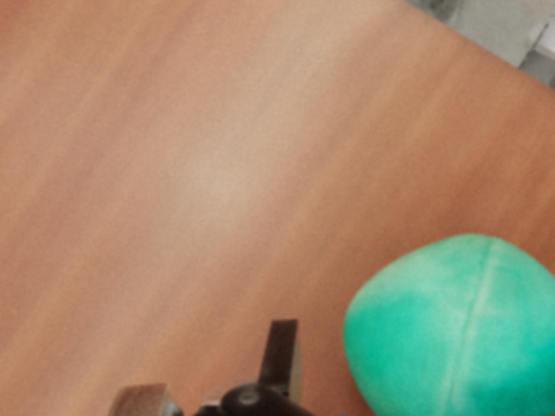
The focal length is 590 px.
<question>As seen in the photo, which lies farther from the camera: the surface at (106, 209) or the green plushy at (498, 354)?
[A] the green plushy at (498, 354)
[B] the surface at (106, 209)</question>
<answer>B</answer>
<question>Find the distance between the surface at (348, 16) and the green plushy at (498, 354).
[A] 9.2 cm
[B] 13.5 cm
[C] 6.3 cm</question>
<answer>B</answer>
<question>Estimate the camera's range to the surface at (484, 223).
[A] 31.9 cm
[B] 19.7 cm</question>
<answer>B</answer>
<question>closer one? the surface at (521, 135) / the surface at (19, 16)
[A] the surface at (521, 135)
[B] the surface at (19, 16)</question>
<answer>A</answer>
